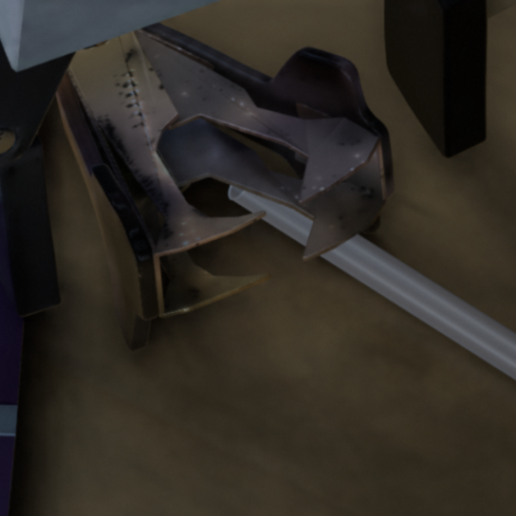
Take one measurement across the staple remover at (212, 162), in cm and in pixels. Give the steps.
Real span ≈ 4.3 cm
Opposite edges: (93, 205), (368, 108)
Apparent span = √((368 - 93)² + (205 - 108)²) = 292 px
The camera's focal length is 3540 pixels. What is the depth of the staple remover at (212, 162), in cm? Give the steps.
Distance = focal length · real span / apparent span = 3540 · 4.3 / 292 = 52.1 cm
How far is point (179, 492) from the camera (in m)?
0.51
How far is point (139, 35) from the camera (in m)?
0.55
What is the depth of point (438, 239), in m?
0.54
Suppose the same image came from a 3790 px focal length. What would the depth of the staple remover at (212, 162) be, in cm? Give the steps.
Distance = focal length · real span / apparent span = 3790 · 4.3 / 292 = 55.8 cm
